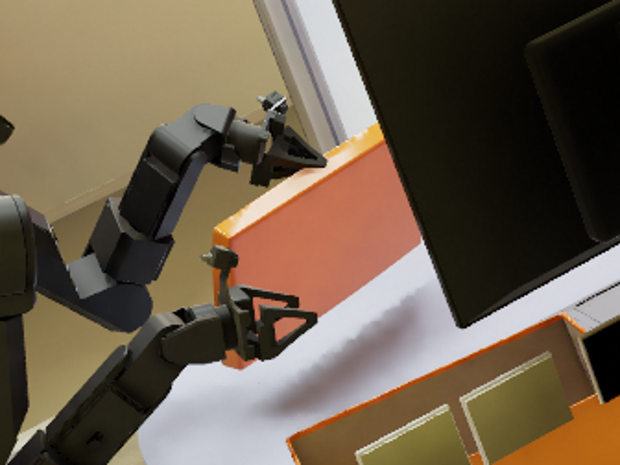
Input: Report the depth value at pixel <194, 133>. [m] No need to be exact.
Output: Relative to the camera, pixel <194, 133> sits at a depth of 2.9 m.
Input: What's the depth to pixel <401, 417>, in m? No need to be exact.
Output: The distance from the camera to pixel <401, 417> is 2.6 m.
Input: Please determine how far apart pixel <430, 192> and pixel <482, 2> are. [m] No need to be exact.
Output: From pixel <430, 192> to pixel <482, 2> it is 0.2 m.
